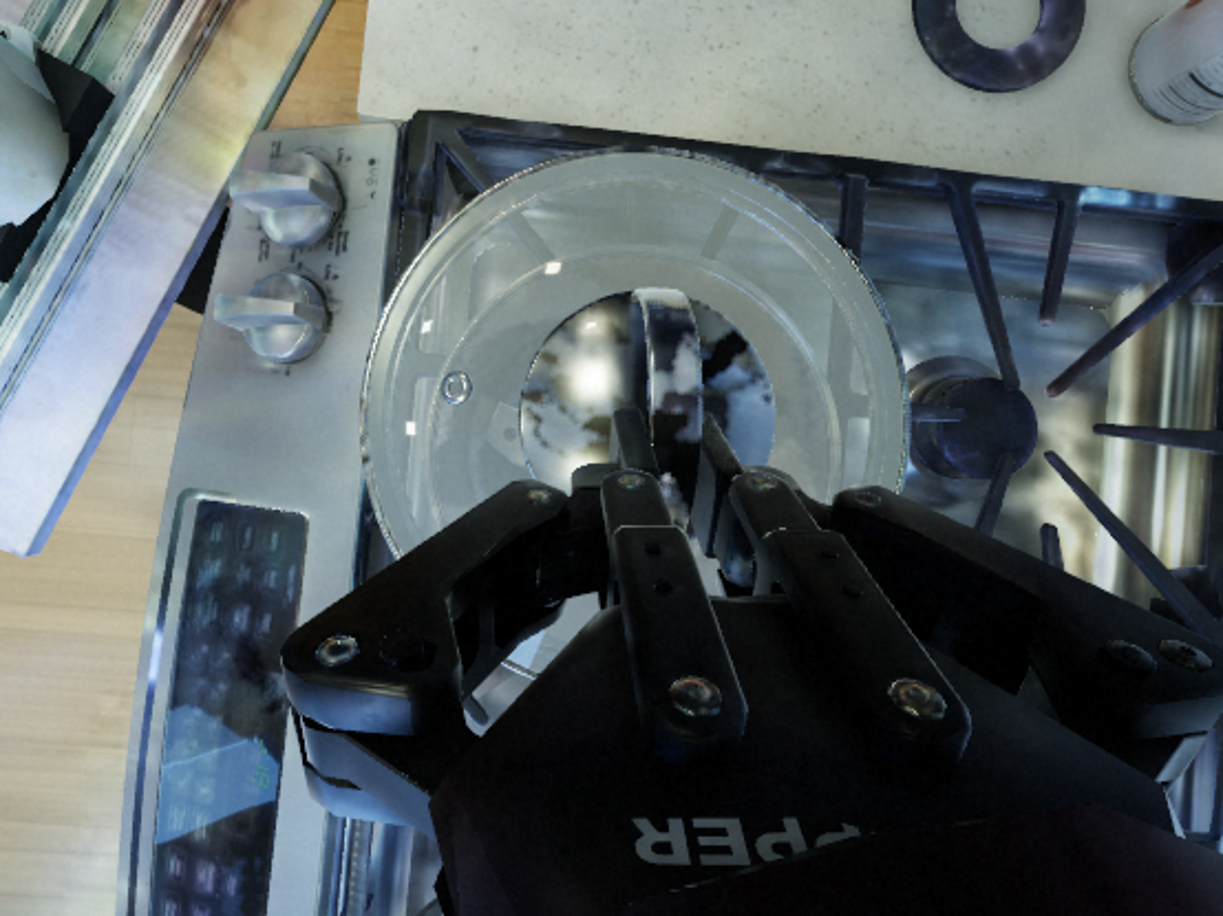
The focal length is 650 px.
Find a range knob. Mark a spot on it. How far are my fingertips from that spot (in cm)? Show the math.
Where the fingertips would meet: at (657, 445), depth ≈ 17.3 cm
Range knob: at (277, 334), depth ≈ 36.7 cm
Ahead = object depth − fingertip depth = 36.7 − 17.3 = 19.4 cm
Right of the fingertips ≈ -18.7 cm
Down from the fingertips ≈ -6.1 cm
Distance = √(ahead² + right² + down²) = √(19.4² + (-18.7)² + (-6.1)²) = 27.6 cm
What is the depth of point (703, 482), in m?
0.15
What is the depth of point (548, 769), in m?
0.07
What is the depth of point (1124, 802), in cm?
7.1
